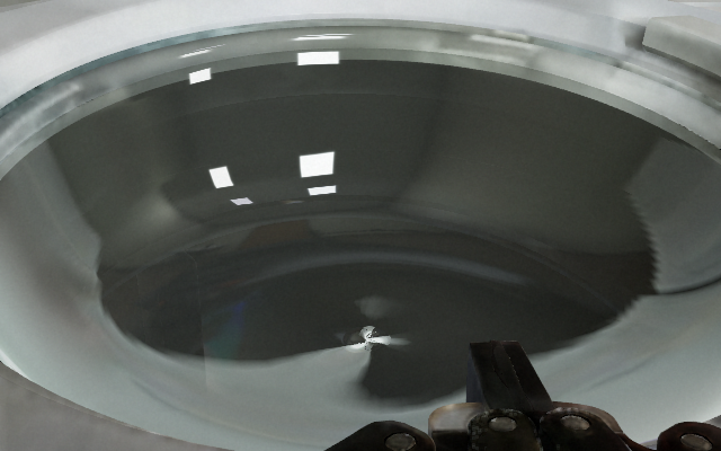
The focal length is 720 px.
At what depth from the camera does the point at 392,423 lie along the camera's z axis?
0.124 metres

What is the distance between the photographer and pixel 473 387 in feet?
0.519

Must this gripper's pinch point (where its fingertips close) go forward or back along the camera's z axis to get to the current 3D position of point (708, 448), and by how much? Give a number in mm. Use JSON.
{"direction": "back", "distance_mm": 54}

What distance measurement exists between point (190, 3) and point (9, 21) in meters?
0.112

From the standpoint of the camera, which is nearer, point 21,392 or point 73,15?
point 21,392

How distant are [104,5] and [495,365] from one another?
38.3 centimetres

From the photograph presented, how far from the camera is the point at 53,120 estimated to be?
399mm

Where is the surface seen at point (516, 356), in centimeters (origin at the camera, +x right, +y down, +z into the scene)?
(3.4, 2.9, 15.8)

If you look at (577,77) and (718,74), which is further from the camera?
(577,77)

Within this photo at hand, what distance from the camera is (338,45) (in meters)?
0.505

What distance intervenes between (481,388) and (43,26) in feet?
1.203

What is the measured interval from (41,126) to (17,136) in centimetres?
2.0

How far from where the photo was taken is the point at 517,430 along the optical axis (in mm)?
121

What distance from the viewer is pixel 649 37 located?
42.7 cm

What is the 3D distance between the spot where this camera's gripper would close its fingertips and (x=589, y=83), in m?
0.337

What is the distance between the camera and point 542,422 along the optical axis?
0.411 ft

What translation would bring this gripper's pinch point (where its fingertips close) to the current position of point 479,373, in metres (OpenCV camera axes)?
(-0.005, -0.005, -0.019)

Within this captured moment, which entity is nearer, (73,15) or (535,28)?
(73,15)

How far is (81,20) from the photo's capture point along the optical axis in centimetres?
42.5

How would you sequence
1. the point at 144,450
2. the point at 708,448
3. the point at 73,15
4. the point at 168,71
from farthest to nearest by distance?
the point at 168,71, the point at 73,15, the point at 144,450, the point at 708,448

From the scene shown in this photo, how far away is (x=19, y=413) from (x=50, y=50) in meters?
0.294

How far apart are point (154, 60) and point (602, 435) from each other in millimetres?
399

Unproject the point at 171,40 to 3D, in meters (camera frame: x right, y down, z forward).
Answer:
(-0.122, -0.119, 0.463)

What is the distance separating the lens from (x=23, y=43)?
1.289 feet

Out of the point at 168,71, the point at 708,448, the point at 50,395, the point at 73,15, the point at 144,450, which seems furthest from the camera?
the point at 168,71

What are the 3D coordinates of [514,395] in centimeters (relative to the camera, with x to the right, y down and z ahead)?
(3.0, 3.3, 14.1)

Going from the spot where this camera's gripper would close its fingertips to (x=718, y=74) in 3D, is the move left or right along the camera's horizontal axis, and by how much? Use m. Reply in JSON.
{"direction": "right", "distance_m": 0.166}
